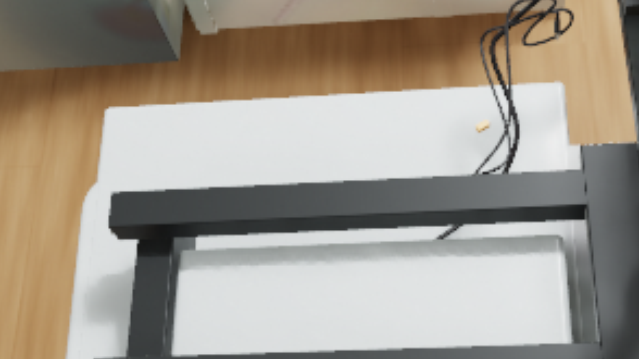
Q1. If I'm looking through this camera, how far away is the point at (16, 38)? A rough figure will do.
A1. Roughly 2.1 m

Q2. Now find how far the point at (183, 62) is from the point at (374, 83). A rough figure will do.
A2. Roughly 0.4 m

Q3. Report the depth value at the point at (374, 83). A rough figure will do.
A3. Roughly 2.1 m

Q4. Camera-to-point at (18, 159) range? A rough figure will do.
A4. Roughly 2.1 m

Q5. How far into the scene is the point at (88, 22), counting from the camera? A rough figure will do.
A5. Roughly 2.0 m

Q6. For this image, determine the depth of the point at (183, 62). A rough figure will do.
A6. Roughly 2.2 m

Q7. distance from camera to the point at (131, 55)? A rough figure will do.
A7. Roughly 2.1 m

